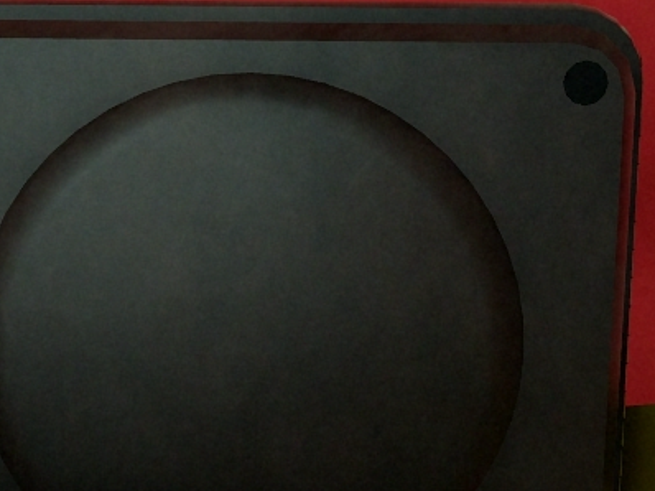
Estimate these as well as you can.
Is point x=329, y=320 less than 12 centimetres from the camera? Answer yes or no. Yes
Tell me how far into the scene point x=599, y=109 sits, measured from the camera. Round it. 9 centimetres
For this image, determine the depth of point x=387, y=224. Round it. 9 centimetres
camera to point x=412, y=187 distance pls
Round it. 9 centimetres
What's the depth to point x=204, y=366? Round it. 9 centimetres
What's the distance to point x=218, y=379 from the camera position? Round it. 9 centimetres
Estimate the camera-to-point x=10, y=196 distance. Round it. 9 centimetres
